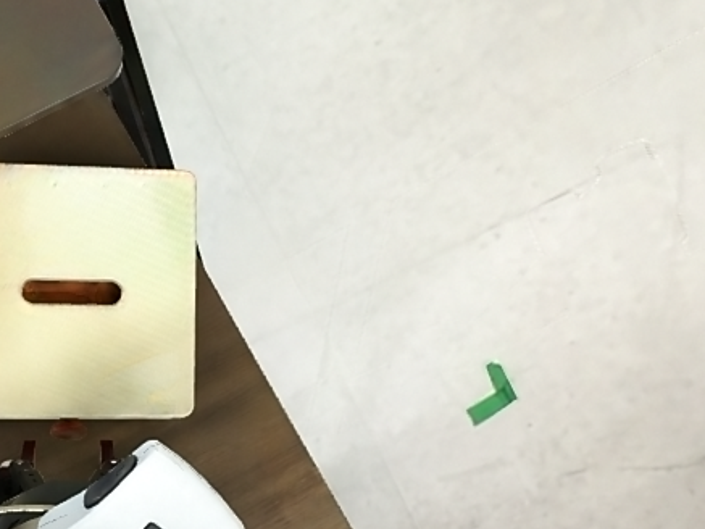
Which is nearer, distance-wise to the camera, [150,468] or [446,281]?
[150,468]

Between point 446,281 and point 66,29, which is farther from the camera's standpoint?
point 446,281

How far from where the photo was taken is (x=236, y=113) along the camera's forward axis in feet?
5.36

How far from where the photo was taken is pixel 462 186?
1.69 metres

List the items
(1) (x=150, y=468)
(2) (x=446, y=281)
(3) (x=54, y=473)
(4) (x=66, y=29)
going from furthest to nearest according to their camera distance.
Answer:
(2) (x=446, y=281) → (3) (x=54, y=473) → (4) (x=66, y=29) → (1) (x=150, y=468)

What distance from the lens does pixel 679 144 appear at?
5.833ft

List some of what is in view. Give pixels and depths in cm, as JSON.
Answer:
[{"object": "wooden box", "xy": [157, 236], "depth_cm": 76.0}]

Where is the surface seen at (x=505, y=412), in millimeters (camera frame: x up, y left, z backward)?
(-193, -199, -1661)

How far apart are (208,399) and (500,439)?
33.55 inches

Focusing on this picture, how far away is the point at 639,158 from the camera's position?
176.0 centimetres

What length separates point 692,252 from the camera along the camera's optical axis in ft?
5.77

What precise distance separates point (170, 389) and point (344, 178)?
3.053 feet

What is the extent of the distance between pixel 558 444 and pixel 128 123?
93.6 cm

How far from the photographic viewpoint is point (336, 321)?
162.5 cm

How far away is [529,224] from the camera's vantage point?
1707mm

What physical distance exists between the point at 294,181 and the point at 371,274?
0.16m

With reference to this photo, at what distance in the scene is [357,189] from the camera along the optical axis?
5.438 feet

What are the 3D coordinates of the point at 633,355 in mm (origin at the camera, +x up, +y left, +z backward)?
(-122, -376, -1715)
